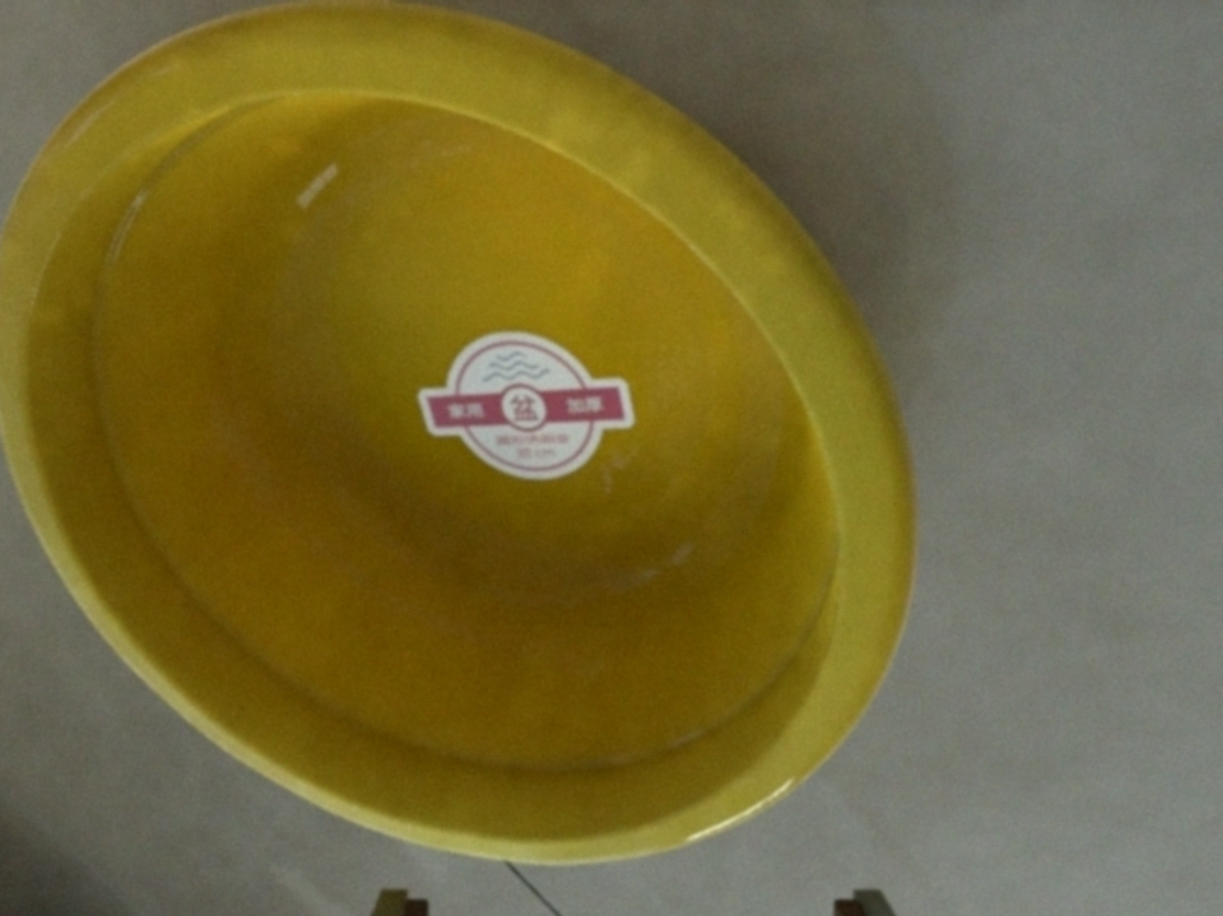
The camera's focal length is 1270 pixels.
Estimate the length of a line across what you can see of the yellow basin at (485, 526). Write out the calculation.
Physical size ≈ 28.7 cm
Opposite edges: (37, 154), (867, 707)
Size in pixels = √((867 - 37)² + (707 - 154)²) = 997 px
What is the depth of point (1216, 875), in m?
0.529
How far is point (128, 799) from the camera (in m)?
0.730
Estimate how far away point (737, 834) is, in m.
0.599
